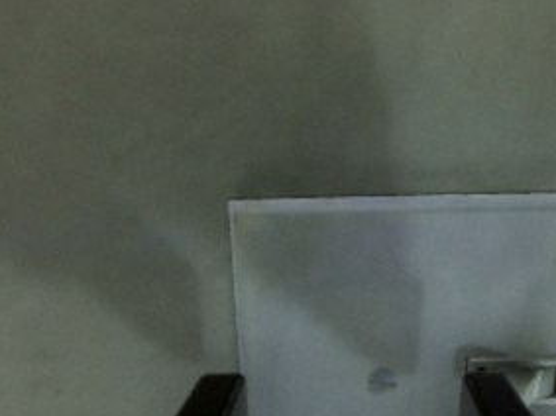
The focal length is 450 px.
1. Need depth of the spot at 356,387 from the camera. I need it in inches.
3.7
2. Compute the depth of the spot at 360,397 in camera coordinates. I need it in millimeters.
93
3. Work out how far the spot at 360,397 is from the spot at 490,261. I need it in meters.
0.041
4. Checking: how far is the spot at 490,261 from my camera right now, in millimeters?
85
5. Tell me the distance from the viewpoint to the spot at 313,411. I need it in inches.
3.7
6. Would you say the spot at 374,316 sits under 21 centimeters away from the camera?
yep
